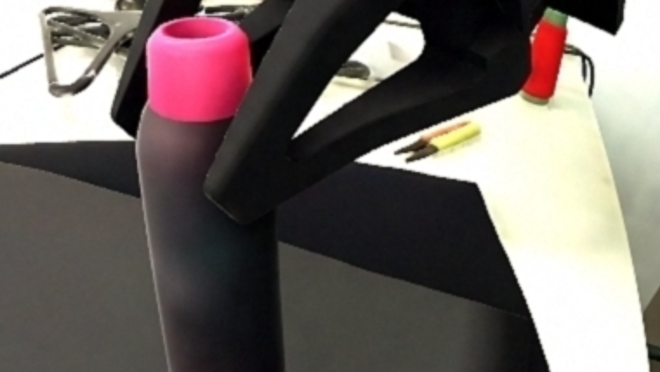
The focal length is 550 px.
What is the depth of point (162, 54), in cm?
9.3
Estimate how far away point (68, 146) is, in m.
0.455
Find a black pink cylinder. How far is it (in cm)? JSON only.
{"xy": [207, 259], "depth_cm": 11.4}
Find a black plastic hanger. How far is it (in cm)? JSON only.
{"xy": [113, 18], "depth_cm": 63.9}
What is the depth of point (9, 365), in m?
0.249
